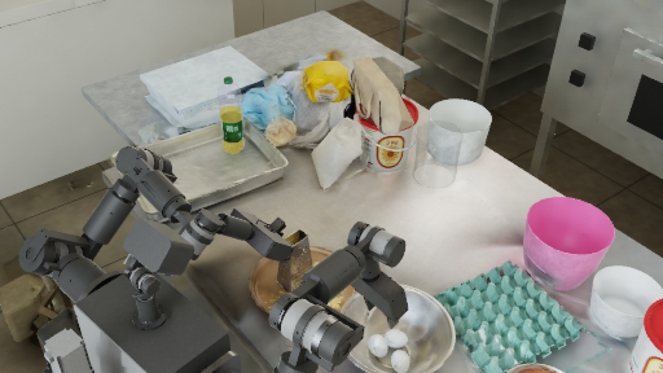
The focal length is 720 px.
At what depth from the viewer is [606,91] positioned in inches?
109.12

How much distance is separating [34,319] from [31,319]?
12 millimetres

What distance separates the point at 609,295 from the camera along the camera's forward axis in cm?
190.7

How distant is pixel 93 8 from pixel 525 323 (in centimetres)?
241.6

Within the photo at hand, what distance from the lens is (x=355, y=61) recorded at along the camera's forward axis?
7.338 ft

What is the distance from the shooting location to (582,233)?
199.7cm

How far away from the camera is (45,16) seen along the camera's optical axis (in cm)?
313.3

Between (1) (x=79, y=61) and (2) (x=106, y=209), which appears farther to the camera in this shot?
(1) (x=79, y=61)

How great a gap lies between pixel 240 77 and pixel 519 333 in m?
1.486

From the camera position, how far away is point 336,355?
1154mm

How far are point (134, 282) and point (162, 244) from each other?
0.105 meters

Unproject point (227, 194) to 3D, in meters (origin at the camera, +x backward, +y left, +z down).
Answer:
(-2.176, 0.314, 0.025)

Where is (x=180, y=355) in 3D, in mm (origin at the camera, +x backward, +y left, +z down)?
(-1389, 290, 324)

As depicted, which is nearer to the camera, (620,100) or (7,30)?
(620,100)

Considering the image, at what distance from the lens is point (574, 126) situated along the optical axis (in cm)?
299.4

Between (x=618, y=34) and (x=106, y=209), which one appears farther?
(x=618, y=34)

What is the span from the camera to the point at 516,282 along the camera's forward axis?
6.283 ft

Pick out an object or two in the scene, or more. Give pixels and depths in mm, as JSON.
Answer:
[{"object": "pink plastic basin", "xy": [574, 233], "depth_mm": 2011}, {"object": "yellow bag", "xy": [324, 80], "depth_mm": 2292}, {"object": "oil bottle", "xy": [232, 110], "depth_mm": 2262}, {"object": "green egg tray", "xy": [492, 317], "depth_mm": 1816}, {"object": "clear cylindrical container", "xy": [439, 141], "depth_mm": 2303}]
